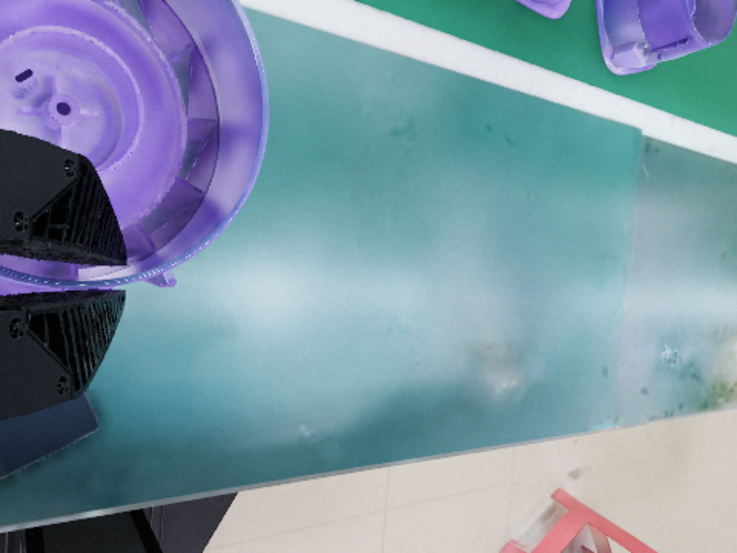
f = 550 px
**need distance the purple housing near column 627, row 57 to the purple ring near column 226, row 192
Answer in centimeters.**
approx 64.3 centimeters

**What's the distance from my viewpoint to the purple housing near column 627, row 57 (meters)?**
0.680 meters or so.

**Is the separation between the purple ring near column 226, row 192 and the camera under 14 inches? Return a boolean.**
true

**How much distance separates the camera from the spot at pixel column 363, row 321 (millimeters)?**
It's roughly 522 millimeters from the lens.

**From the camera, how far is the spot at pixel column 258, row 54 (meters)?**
About 0.186 meters.

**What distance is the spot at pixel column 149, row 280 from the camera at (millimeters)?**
Somewhere near 197 millimeters.

